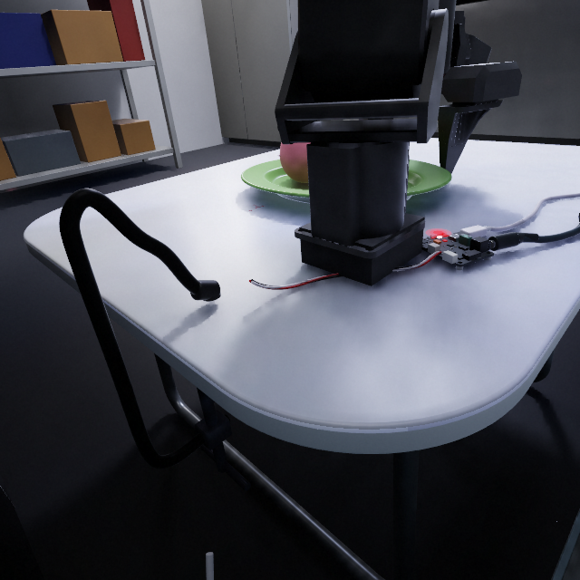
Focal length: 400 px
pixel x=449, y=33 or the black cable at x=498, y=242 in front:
The black cable at x=498, y=242
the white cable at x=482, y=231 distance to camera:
29.2 cm
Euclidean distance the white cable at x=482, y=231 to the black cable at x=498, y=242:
2.9 cm
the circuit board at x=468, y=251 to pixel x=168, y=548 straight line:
43.8 cm
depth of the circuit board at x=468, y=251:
26.7 cm
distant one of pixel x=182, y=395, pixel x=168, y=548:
Pixel x=182, y=395
